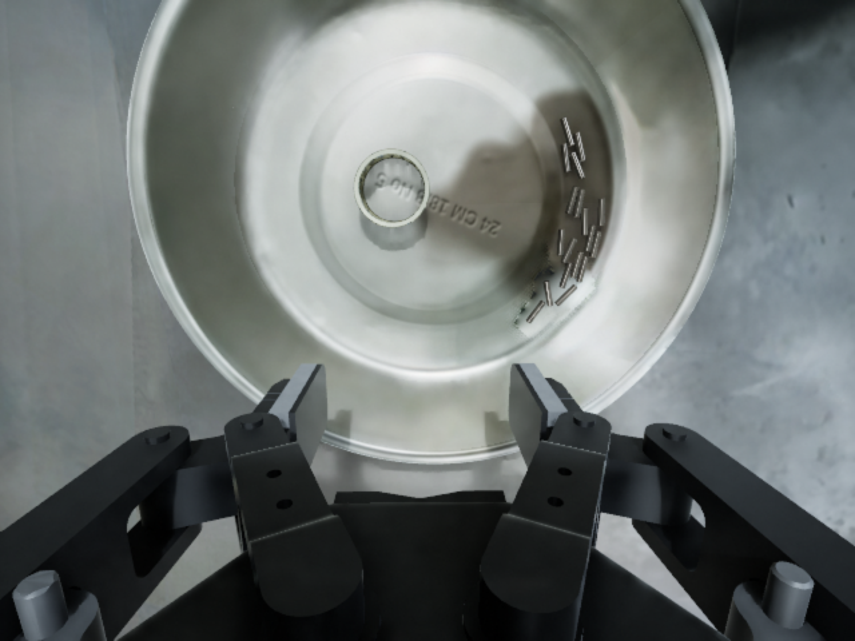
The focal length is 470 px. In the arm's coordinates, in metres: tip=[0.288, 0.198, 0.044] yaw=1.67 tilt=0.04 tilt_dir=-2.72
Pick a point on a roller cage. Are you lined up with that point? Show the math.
Roller cage: at (417, 212)
Spot straight below the gripper: (420, 323)
Offset right in the image ≈ -0.002 m
Offset up in the image ≈ 0.055 m
Image right, in the arm's axes = (cos(yaw), sin(yaw)) = (cos(1.67), sin(1.67)) = (-0.099, 0.995)
Image up, in the arm's axes = (-sin(yaw), cos(yaw)) = (-0.995, -0.099)
Move = offset right * image right + offset up * image up = -0.002 * (-0.099, 0.995) + 0.055 * (-0.995, -0.099) = (-0.055, -0.007) m
Goal = tip + move = (0.288, 0.198) + (-0.055, -0.007) = (0.233, 0.191) m
Length of the move = sqrt((-0.055)^2 + (-0.007)^2) = 0.055 m
Lined up (within 0.02 m)? 0.055 >= 0.02, so no
